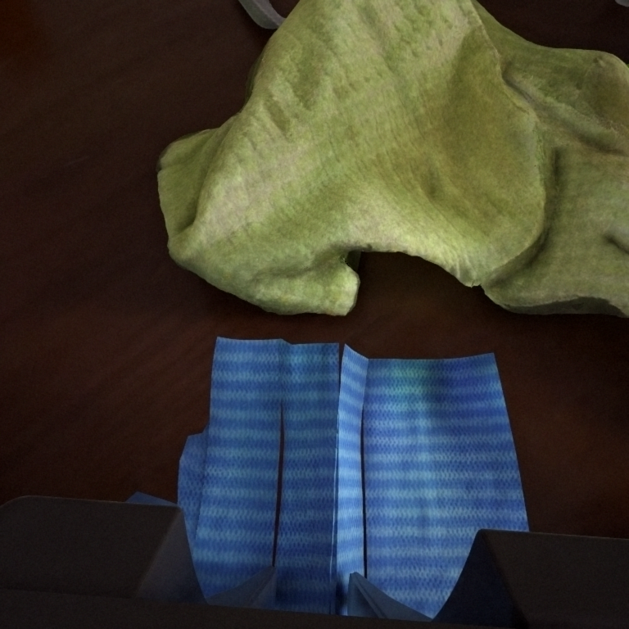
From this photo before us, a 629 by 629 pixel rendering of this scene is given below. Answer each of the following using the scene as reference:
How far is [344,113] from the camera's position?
9.47 inches

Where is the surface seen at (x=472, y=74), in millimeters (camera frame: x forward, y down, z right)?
(265, -140, 93)

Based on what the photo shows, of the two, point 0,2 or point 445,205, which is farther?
point 0,2

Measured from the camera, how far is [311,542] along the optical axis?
14.7 centimetres

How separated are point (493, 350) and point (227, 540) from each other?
177 millimetres

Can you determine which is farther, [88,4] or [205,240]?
[88,4]

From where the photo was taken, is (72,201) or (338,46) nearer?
(338,46)

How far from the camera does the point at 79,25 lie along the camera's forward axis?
0.357m

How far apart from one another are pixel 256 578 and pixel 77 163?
11.53 inches

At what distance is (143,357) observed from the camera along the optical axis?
256 millimetres

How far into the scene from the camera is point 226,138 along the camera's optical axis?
8.86 inches

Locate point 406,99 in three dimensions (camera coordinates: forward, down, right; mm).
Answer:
(261, -124, 53)

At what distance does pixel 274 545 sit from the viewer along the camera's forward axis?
22.1 cm

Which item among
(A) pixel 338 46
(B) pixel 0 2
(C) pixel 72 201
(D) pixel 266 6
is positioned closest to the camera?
(A) pixel 338 46

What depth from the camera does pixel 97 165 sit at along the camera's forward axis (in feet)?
1.005

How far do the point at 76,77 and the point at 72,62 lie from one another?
0.016 meters

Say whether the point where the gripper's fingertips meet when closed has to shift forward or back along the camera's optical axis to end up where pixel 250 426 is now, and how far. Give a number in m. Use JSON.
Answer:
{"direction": "forward", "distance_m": 0.023}

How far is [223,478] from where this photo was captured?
0.162m

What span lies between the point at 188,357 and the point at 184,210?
0.081m

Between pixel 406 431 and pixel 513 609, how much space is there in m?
0.141

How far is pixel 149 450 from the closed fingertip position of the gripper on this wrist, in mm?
126

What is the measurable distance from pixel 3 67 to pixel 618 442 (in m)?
0.479

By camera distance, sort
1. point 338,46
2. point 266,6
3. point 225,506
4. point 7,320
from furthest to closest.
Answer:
point 266,6 → point 7,320 → point 338,46 → point 225,506

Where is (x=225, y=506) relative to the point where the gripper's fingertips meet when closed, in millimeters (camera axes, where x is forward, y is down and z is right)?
(14, -18, -29)

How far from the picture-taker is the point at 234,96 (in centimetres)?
32.9

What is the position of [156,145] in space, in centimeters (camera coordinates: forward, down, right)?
(31.3, -11.7, -10.9)

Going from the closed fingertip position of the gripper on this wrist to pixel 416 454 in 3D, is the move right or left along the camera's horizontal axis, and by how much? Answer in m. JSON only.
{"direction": "right", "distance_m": 0.041}
